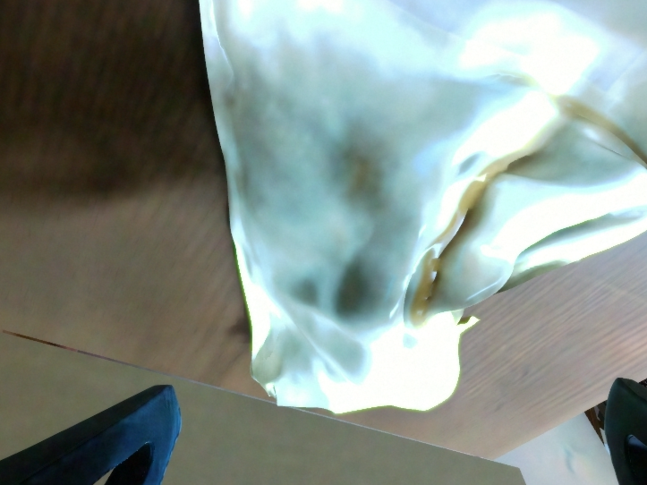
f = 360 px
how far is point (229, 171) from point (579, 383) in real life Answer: They're about 28.1cm apart.
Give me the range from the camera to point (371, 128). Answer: Looks like 10.1cm.
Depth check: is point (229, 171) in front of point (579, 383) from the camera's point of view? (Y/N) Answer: Y
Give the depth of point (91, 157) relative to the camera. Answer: Estimated at 14.4cm.
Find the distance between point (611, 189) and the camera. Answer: Roughly 8.3cm.
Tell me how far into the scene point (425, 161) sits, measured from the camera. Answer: Somewhere near 9.6cm.
